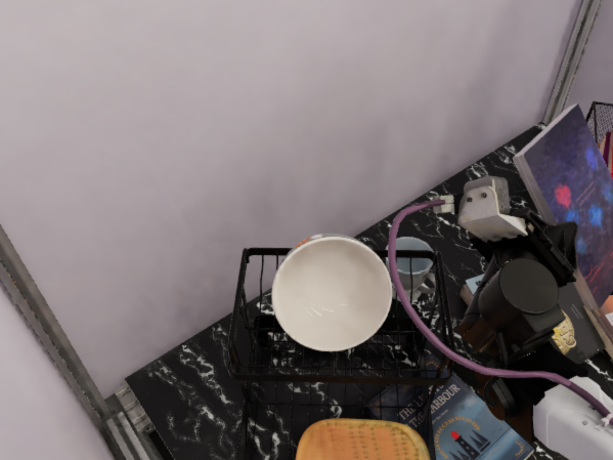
Q: What's the depth of the dark purple book located at [573, 162] in this frame? Tell me briefly.
A: Around 71.5cm.
Q: How long would a straight line from the spot at [414, 379] to the dark purple book located at [573, 162] be? Tell me briefly.
A: Roughly 33.2cm.
Q: Of the spot at [376, 220] and the black wire dish rack located at [407, 327], which is a longer way from the camera? Tell me briefly.
A: The spot at [376, 220] is the more distant one.
Q: distance camera the spot at [336, 159]
Tell me briefly.
A: Somewhere near 102.0cm.
Q: How far into the scene is the spot at [79, 278], counting from the camera? Tell me briefly.
A: 79.6cm or so.
Q: how far is it the spot at [124, 123] to the black wire dish rack located at [407, 327]
Tell me briefly.
A: Around 55.6cm.
Q: Tell me the distance from the viewpoint to the spot at [414, 379]. Tell me briefly.
A: Its depth is about 68.0cm.
